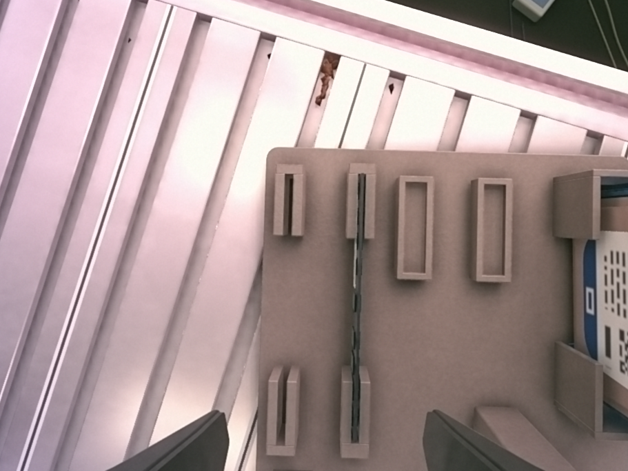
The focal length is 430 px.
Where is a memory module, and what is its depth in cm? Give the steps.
Pixel: (355, 350)
Edges: (353, 438), (360, 174)
Apparent span = √((360 − 353)² + (438 − 174)²) = 264 px
Physical span ≈ 13.4 cm
Distance = focal length × physical span / apparent span = 430 × 13.4 / 264 = 21.8 cm
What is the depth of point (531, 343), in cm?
24.1
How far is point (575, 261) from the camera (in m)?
0.23
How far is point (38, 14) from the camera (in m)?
0.26
